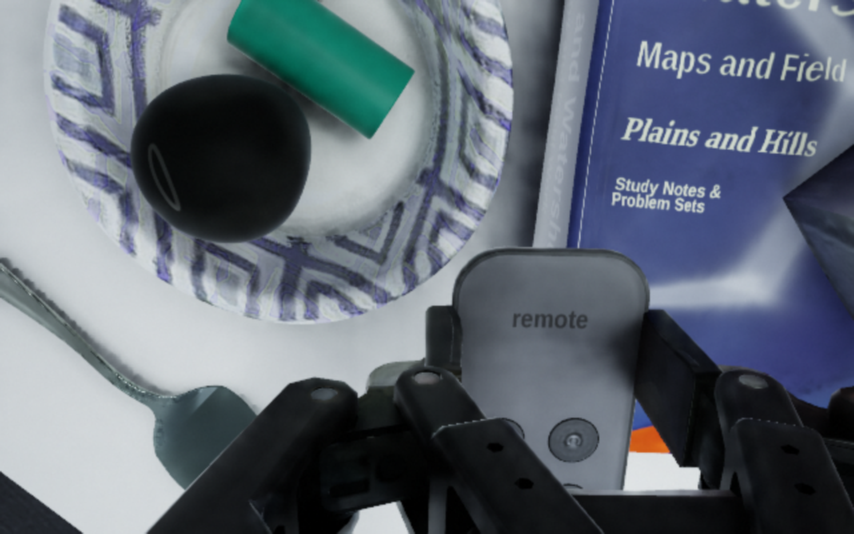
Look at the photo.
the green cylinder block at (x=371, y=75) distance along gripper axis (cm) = 7.5
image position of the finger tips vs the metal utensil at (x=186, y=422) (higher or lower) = higher
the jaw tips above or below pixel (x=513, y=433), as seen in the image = above
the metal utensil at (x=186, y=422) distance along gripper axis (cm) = 9.5
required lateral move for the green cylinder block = left
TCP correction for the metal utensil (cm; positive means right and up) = -13.0, -8.4
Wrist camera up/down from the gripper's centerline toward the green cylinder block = up
